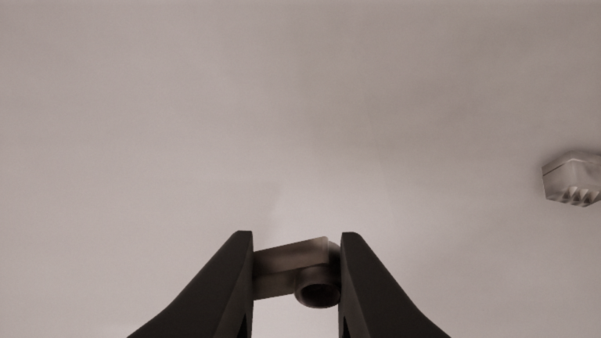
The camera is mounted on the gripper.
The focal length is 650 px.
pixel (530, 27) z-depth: 10 centimetres.
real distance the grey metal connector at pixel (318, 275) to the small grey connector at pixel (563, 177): 6 centimetres.
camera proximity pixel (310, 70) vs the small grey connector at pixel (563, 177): Pixel (310, 70).
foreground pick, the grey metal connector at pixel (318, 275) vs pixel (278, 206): The grey metal connector at pixel (318, 275).
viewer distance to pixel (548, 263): 19 centimetres.
